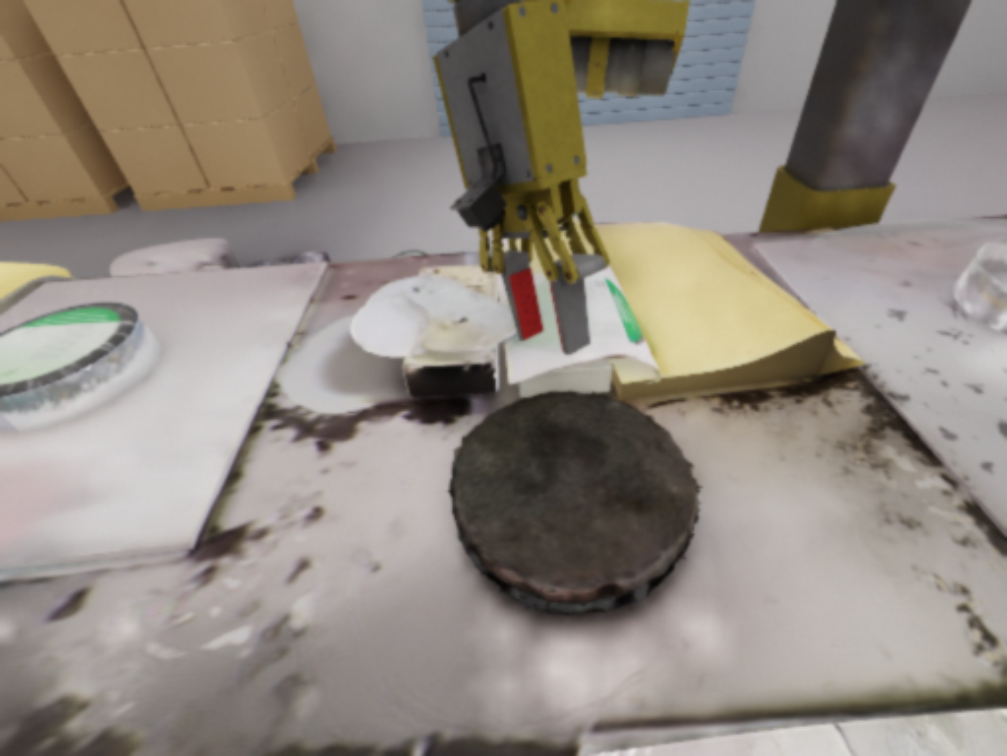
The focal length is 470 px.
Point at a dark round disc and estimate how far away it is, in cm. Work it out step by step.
Pixel: (591, 518)
Edges: (456, 523), (692, 469)
Size in the image = sqrt((692 - 456)^2 + (523 - 469)^2) = 242 px
Physical size ≈ 19.8 cm
Distance from the camera = focal length * physical size / size in the image = 470 * 19.8 / 242 = 38.5 cm
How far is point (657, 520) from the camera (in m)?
0.35
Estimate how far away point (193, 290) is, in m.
0.74
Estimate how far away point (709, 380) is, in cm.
49.8
